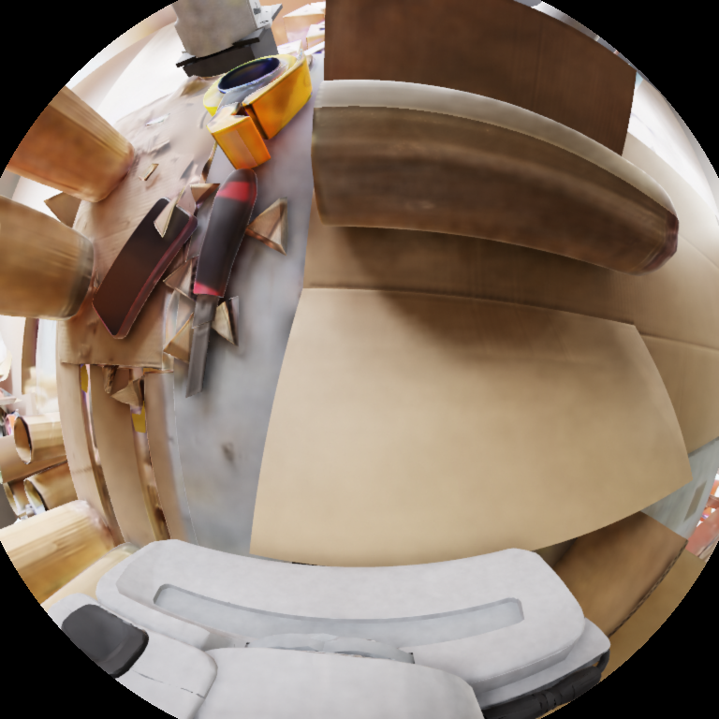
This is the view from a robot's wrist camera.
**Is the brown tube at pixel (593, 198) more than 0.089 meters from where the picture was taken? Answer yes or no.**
yes

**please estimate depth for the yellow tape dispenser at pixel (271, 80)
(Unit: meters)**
0.173 meters

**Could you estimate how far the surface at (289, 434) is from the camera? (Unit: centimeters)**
15.3 centimeters

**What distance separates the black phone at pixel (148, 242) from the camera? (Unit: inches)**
8.5 inches

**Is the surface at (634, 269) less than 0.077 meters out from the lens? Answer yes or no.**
no

